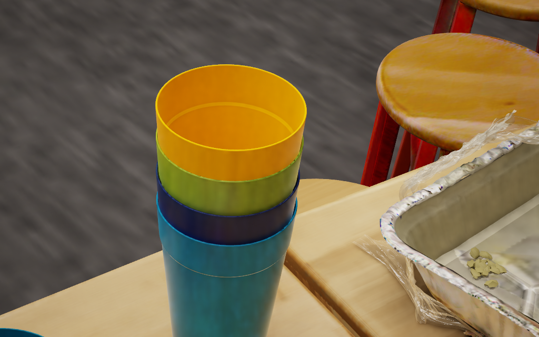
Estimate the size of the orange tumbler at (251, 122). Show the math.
Physical size ≈ 9.7 cm
Opposite edges: (156, 122), (305, 122)
Size in the image = 305 - 156 = 149 px
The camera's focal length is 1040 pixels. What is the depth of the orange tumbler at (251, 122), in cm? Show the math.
Distance = focal length · physical size / size in the image = 1040 · 9.7 / 149 = 67.7 cm
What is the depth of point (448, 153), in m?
1.454
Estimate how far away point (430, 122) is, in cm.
144.5
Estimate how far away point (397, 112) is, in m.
1.470
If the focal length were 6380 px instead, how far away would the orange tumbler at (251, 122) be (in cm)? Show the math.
Distance = focal length · physical size / size in the image = 6380 · 9.7 / 149 = 415.3 cm
